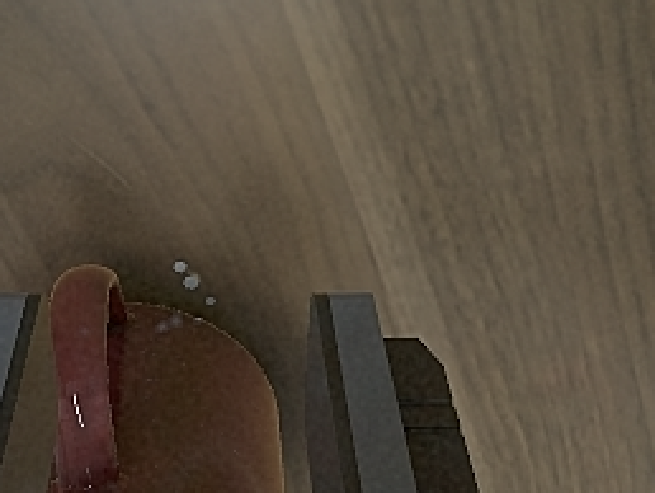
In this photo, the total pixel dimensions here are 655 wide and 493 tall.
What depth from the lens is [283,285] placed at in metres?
0.29

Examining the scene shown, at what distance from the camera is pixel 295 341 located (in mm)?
301

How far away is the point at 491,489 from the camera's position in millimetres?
339

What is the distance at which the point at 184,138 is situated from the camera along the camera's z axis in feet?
0.87

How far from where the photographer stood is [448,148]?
0.896 feet

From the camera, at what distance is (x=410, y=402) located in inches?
4.79

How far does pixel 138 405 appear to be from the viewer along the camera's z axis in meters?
0.25

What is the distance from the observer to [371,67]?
0.26m

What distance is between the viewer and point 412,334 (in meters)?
0.30
